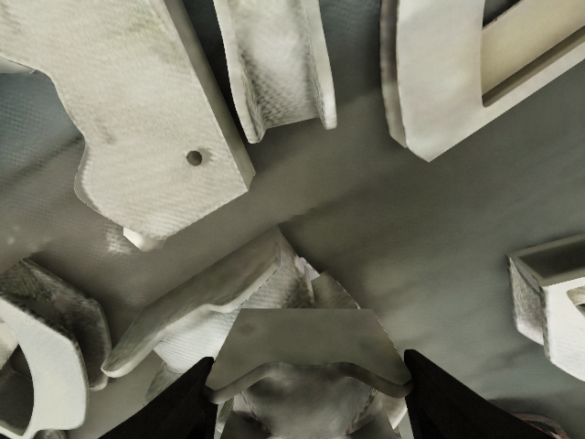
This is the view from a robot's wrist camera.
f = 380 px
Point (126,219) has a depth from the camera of 15.6 centimetres.
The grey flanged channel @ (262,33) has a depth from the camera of 12.0 centimetres.
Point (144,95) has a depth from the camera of 13.9 centimetres.
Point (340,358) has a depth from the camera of 10.6 centimetres.
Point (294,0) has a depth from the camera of 11.6 centimetres.
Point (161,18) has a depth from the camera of 13.0 centimetres.
